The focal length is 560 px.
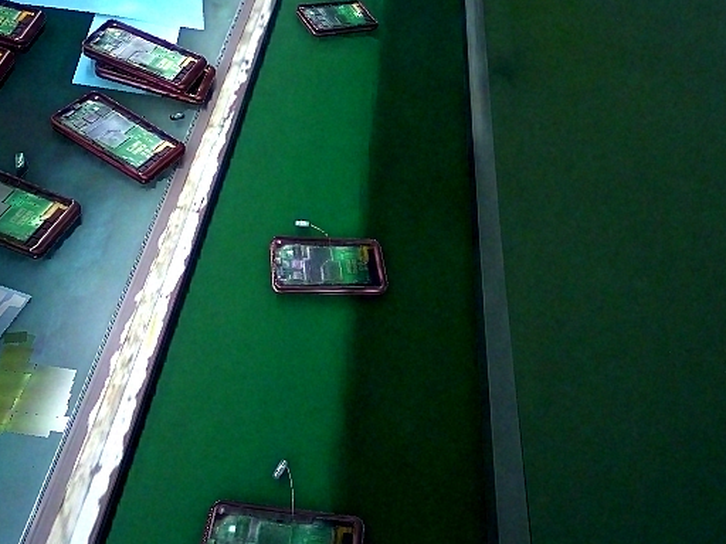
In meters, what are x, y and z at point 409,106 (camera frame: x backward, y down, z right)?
(-0.721, -0.216, 0.061)

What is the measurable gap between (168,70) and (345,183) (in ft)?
0.709

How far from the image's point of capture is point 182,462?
1.408 ft

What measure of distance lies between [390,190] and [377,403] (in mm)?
246

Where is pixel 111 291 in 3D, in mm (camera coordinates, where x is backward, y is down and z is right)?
(-466, 14, -200)

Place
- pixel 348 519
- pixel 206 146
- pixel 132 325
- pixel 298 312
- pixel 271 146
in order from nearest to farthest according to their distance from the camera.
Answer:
pixel 348 519 → pixel 132 325 → pixel 298 312 → pixel 206 146 → pixel 271 146

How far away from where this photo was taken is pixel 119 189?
20.38 inches

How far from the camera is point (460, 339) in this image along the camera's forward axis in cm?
55.1

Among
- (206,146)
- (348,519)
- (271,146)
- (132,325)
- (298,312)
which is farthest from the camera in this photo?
(271,146)

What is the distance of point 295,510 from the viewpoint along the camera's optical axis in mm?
418

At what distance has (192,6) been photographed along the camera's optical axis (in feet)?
2.229

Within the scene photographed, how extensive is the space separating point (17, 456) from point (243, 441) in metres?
0.145

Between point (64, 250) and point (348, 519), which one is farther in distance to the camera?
point (64, 250)

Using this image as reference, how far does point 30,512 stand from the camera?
1.239 feet

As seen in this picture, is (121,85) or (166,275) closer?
(166,275)

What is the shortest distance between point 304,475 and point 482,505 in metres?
0.148

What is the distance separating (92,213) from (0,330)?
0.120m

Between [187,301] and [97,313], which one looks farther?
[187,301]

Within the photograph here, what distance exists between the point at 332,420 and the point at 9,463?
22.0 centimetres

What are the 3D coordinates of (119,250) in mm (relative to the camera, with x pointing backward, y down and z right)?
(-486, -20, -204)

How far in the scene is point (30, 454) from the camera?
1.291ft

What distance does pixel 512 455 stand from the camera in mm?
481

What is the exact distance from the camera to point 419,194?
0.640 m
